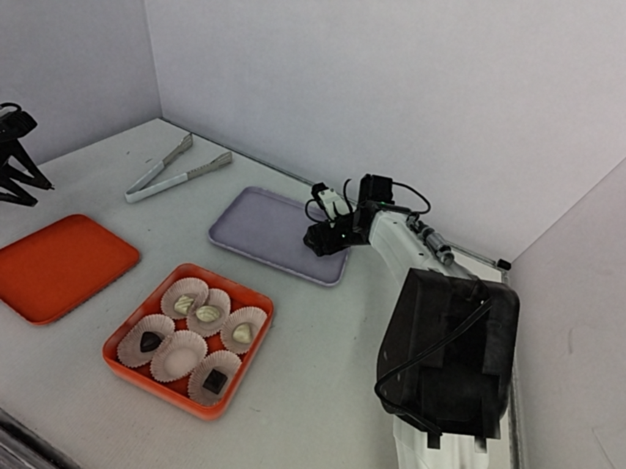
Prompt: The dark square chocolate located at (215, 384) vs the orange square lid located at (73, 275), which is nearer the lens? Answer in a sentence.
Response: Depth-wise, of the dark square chocolate located at (215, 384) and the orange square lid located at (73, 275), the nearer is the dark square chocolate.

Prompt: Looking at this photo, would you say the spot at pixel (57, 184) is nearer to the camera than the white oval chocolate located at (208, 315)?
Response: nope

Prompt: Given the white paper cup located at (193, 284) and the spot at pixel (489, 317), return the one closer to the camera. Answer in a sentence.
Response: Of the white paper cup located at (193, 284) and the spot at pixel (489, 317), the shallower in depth is the spot at pixel (489, 317).

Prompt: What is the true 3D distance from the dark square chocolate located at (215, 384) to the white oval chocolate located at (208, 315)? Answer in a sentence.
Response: Taking depth into account, the dark square chocolate located at (215, 384) and the white oval chocolate located at (208, 315) are 11.1 centimetres apart.

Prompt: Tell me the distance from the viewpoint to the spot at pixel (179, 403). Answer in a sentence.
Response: Along the camera's viewing axis, the spot at pixel (179, 403) is 39.7 centimetres out.

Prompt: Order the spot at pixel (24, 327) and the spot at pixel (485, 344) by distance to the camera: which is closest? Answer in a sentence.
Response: Comparing how far the spot at pixel (24, 327) and the spot at pixel (485, 344) are from the camera, the nearer is the spot at pixel (485, 344).

